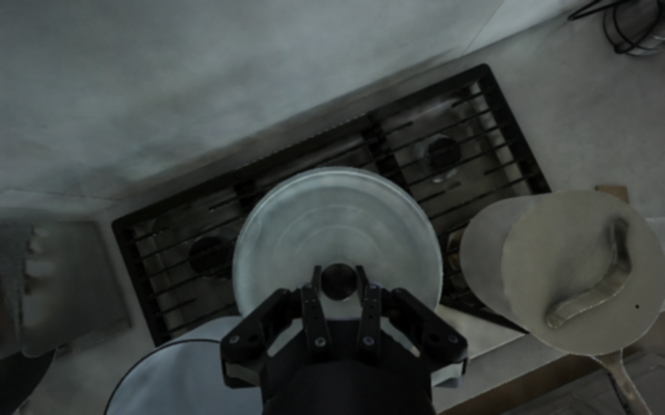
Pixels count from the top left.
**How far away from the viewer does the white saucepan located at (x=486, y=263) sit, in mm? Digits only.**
287

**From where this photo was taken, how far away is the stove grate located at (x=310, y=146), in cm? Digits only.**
38.9

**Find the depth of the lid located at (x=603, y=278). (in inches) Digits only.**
9.0

